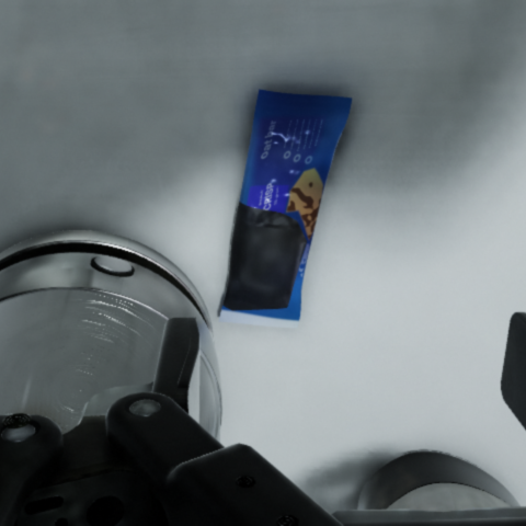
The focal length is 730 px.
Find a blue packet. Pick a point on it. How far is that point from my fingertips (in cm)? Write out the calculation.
Where the fingertips would meet: at (346, 338), depth: about 17.1 cm
Blue packet: at (281, 202), depth: about 39.7 cm
Forward = object depth - fingertip depth = 39.7 - 17.1 = 22.6 cm
Right of the fingertips: about -0.3 cm
Down from the fingertips: about -5.1 cm
Total distance = sqrt(forward^2 + right^2 + down^2) = sqrt(22.6^2 + (-0.3)^2 + (-5.1)^2) = 23.2 cm
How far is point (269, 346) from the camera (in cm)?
45.0
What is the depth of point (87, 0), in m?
0.357
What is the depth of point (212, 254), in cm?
42.0
